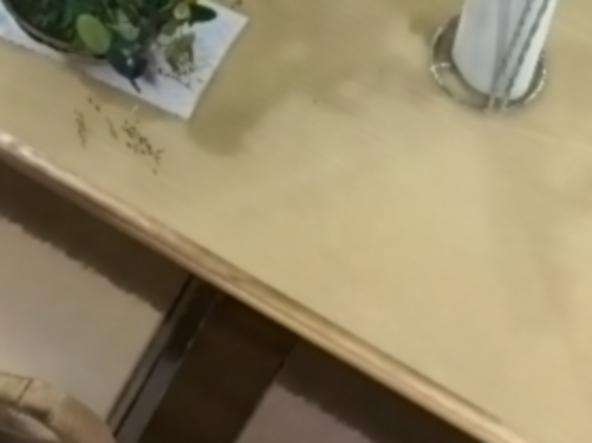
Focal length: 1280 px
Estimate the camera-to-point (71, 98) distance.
4.4 ft.

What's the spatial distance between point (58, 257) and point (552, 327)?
2.0 ft.

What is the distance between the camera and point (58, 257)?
5.1 ft.

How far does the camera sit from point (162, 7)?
4.2 ft.

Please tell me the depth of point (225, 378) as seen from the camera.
6.5 ft.

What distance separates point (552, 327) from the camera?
4.2 ft.

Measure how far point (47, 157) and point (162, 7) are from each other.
0.6 ft.

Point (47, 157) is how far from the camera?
4.3 ft.

